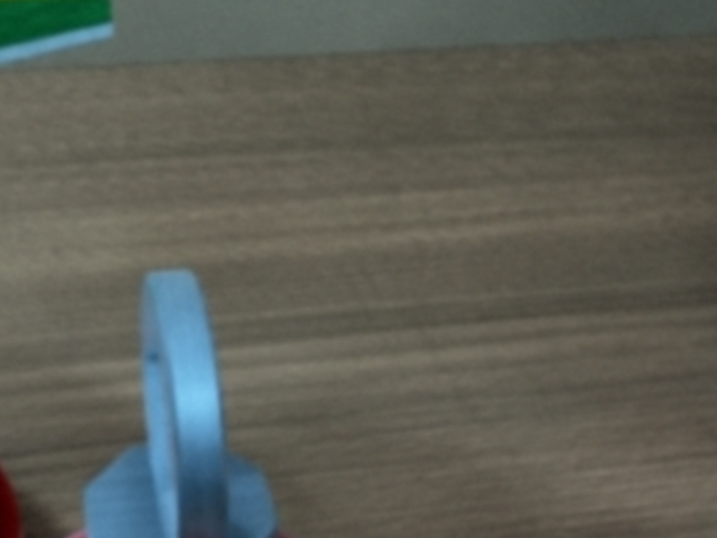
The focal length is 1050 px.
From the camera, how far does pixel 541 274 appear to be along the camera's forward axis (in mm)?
407

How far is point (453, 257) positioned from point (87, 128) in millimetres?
184

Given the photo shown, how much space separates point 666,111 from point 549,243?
151 millimetres

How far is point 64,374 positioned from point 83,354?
12 mm

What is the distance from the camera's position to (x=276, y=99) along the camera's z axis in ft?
1.699

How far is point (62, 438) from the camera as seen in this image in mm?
307

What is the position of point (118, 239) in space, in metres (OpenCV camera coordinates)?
(-0.093, -0.012, 0.401)

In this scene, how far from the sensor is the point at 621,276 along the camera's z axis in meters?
0.411

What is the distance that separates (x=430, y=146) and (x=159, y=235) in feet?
0.470

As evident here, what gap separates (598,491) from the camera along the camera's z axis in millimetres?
313

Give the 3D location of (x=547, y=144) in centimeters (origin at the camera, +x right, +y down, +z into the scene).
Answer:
(8.5, -5.7, 49.9)

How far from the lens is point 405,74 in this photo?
555mm

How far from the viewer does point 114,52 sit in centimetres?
53.4

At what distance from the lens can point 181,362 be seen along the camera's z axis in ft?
0.196

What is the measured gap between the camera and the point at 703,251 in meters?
0.431

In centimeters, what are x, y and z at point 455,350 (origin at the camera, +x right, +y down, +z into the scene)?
(3.2, 2.7, 36.2)
